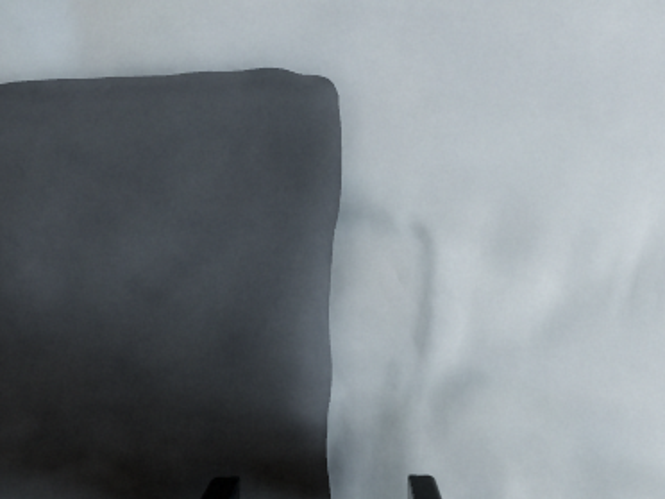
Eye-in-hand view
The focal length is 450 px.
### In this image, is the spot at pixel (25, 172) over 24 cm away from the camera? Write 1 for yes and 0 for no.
0

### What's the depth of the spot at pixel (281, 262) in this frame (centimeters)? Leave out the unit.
12.7

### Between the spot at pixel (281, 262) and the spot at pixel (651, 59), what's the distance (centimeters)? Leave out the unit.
12.0

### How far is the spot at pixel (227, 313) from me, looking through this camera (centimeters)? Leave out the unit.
12.9

